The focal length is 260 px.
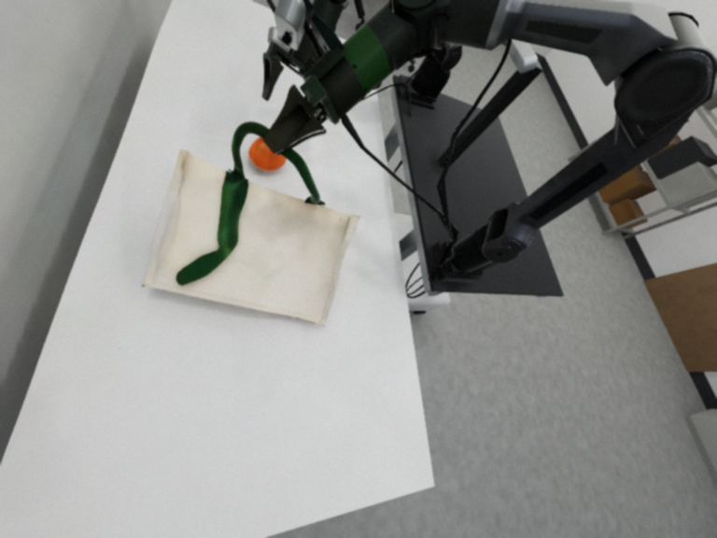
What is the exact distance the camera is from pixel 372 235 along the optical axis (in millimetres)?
697

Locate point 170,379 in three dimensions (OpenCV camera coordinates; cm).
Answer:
(-31.2, 18.3, 43.4)

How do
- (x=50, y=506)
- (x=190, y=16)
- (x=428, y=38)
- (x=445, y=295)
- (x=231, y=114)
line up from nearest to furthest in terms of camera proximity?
(x=428, y=38) → (x=50, y=506) → (x=231, y=114) → (x=190, y=16) → (x=445, y=295)

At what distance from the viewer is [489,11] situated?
260 millimetres

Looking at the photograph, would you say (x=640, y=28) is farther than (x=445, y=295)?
No

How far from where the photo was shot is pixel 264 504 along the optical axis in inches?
16.63

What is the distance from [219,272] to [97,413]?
0.863ft

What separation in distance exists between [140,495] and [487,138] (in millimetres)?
1258

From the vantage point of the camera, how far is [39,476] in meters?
0.35

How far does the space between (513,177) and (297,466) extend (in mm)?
1043

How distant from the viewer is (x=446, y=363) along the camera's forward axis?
59.24 inches

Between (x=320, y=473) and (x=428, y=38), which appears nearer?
(x=428, y=38)

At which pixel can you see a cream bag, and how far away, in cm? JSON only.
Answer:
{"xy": [214, 210], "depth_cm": 45.9}

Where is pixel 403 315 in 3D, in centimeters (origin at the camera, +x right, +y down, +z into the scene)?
(11.2, 11.4, 64.6)

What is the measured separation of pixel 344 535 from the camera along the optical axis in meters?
1.04

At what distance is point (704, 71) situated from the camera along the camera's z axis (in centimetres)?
22.2

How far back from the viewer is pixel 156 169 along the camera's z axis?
54.7cm

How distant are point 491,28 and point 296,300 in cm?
47.6
